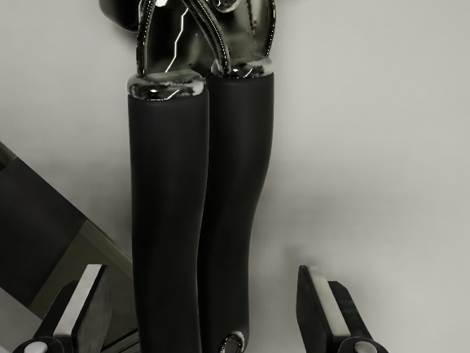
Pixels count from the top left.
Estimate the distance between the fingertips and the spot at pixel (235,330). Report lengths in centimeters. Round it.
About 4 centimeters.
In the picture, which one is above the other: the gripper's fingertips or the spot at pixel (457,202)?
The spot at pixel (457,202) appears above the gripper's fingertips in the picture.
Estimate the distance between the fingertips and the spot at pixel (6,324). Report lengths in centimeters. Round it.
About 11 centimeters.
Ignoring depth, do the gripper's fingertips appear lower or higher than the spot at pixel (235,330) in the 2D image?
The gripper's fingertips are higher in the 2D image.
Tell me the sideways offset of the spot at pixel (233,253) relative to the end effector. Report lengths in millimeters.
For the spot at pixel (233,253): 11 millimeters to the right.
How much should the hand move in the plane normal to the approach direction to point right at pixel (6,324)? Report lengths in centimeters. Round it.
The sideways and vertical offset from the gripper's axis to pixel (6,324) is 9 centimeters to the left and 5 centimeters down.
